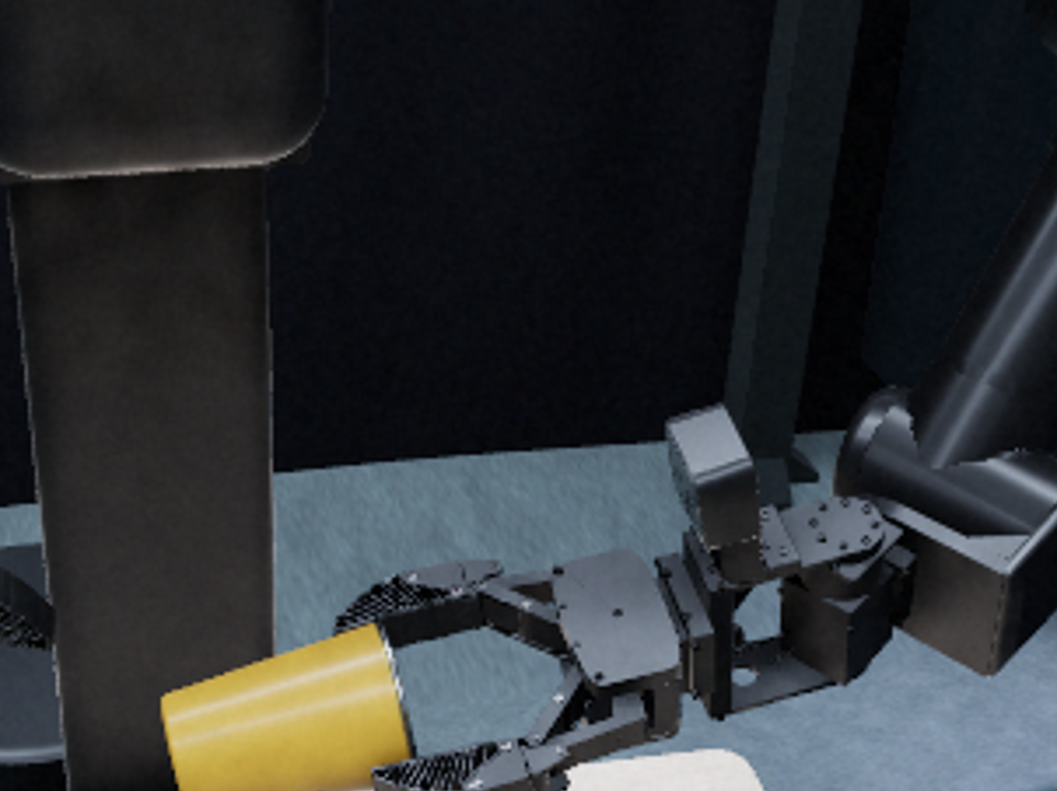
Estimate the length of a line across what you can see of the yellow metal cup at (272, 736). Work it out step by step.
Real span: about 11.1 cm
Opposite edges: (175, 769), (402, 694)
Span in pixels = sqrt((402 - 175)^2 + (769 - 694)^2) = 239 px
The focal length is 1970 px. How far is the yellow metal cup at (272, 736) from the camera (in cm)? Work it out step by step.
Distance from the camera = focal length * real span / span in pixels = 1970 * 11.1 / 239 = 91.5 cm
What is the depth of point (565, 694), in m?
0.922
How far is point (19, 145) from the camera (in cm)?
93.5
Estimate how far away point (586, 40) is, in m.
2.578
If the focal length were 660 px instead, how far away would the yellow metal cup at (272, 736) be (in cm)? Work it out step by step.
Distance from the camera = focal length * real span / span in pixels = 660 * 11.1 / 239 = 30.7 cm
